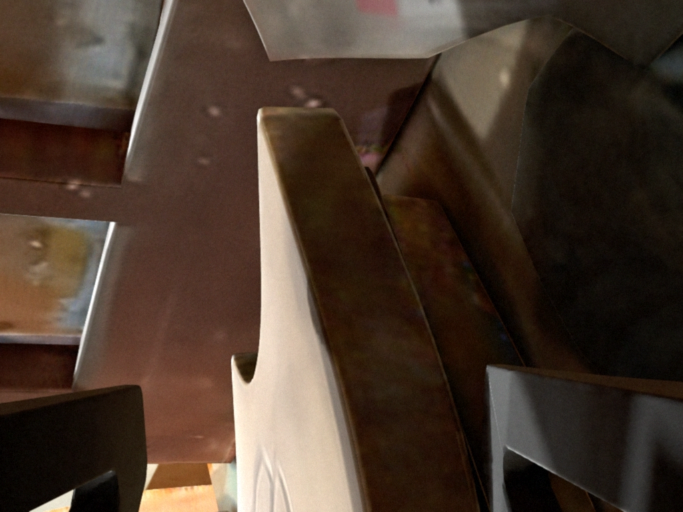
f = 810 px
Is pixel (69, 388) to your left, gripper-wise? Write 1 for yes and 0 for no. 1
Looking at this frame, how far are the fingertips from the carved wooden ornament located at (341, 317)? ~1.5 cm
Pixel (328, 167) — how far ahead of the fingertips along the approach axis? ~3.5 cm
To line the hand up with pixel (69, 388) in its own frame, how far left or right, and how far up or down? 10.1 cm left; 8.0 cm down
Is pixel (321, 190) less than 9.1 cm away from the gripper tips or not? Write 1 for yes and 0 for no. 1
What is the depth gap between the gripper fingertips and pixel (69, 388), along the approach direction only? ~18.0 cm
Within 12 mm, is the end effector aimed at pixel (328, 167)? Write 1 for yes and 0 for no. 0
